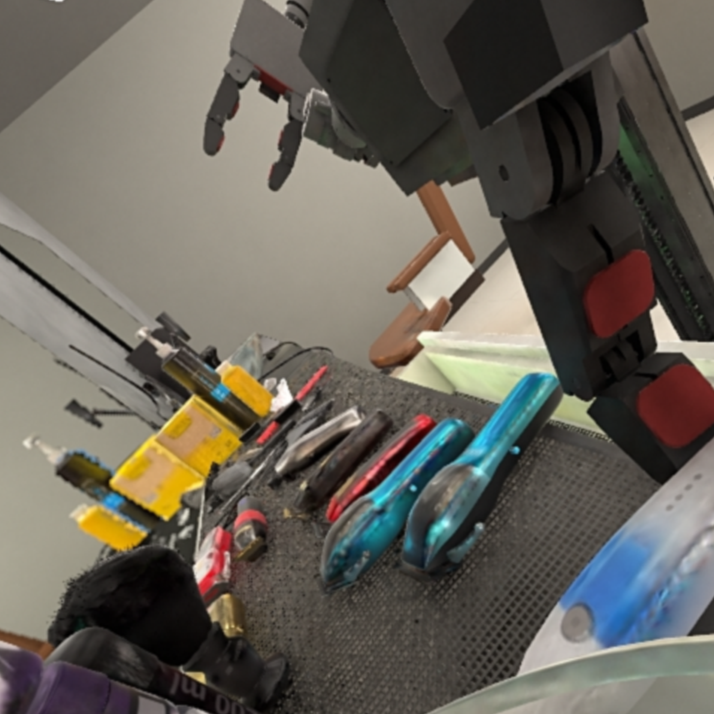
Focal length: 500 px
What's the depth of the blue clipper at (447, 529) in this frame (centimeters)? Tell me briefly.
Answer: About 28.8cm.
The spot at (448, 674) — depth (centimeters)? Tell me briefly.
Answer: Maybe 23.3cm.
Tell me the distance from the camera to the spot at (78, 538). (in centimeters) Tell me briefly.
Answer: I'd say 61.6cm.
